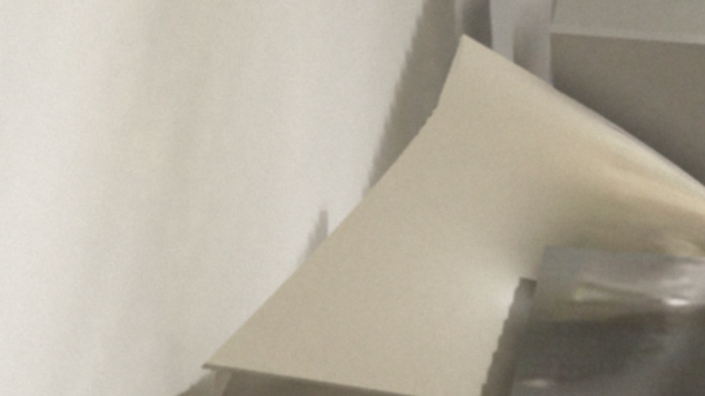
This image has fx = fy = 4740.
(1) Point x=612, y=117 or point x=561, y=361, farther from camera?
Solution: point x=612, y=117
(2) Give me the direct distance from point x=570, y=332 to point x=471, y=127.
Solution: 7.5 cm
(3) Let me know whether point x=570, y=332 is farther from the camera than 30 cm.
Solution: yep
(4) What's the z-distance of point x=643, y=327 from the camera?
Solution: 70.6 cm
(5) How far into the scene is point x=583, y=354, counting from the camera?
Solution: 69.9 cm
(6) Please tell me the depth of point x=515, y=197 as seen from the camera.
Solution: 75.4 cm
